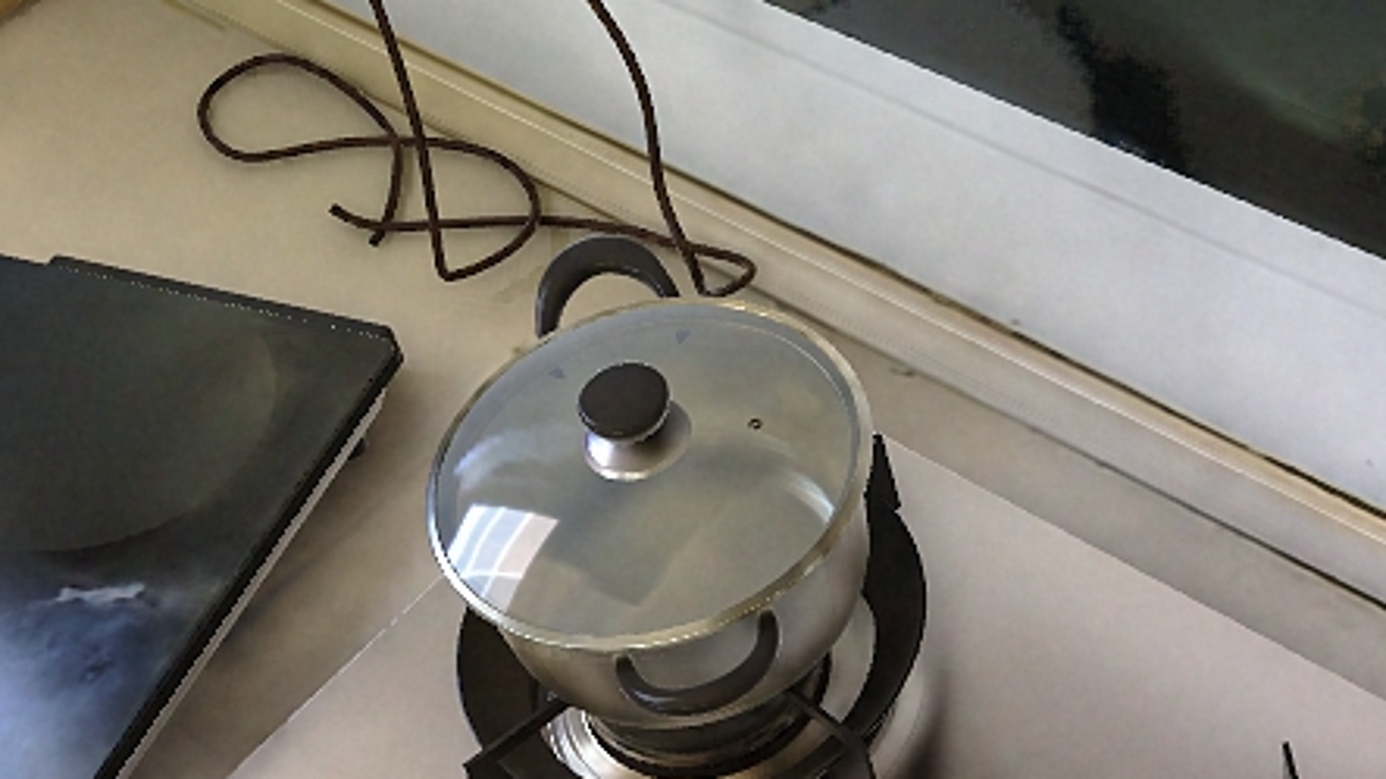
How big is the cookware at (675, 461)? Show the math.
True size ≈ 21.4 cm
Edges: (444, 577), (853, 373)
Size in the image = √((853 - 444)² + (577 - 373)²) = 457 px
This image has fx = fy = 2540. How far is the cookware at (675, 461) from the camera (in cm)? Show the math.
Distance = focal length × true size / size in the image = 2540 × 21.4 / 457 = 118.9 cm
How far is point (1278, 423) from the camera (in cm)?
129.0
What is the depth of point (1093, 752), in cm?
126.0
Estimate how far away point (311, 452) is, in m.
1.402
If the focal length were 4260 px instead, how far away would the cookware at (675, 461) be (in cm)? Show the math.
Distance = focal length × true size / size in the image = 4260 × 21.4 / 457 = 199.5 cm
